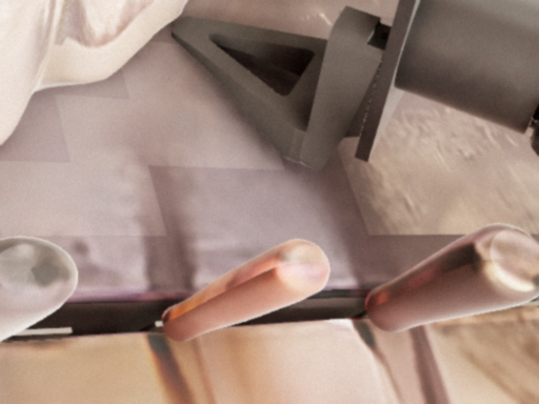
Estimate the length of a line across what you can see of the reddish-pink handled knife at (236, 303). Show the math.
Real span ≈ 1.7 cm
Endpoints: (222, 275), (245, 321)
Span in pixels = √((245 - 222)² + (321 - 275)²) = 51 px
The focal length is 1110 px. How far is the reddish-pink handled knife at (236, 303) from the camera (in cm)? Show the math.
Distance from the camera = focal length · real span / span in pixels = 1110 · 1.7 / 51 = 37.0 cm
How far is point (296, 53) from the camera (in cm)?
49.1
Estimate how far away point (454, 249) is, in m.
0.37
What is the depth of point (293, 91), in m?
0.47
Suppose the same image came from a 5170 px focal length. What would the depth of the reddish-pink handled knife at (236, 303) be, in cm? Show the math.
Distance from the camera = focal length · real span / span in pixels = 5170 · 1.7 / 51 = 172.3 cm
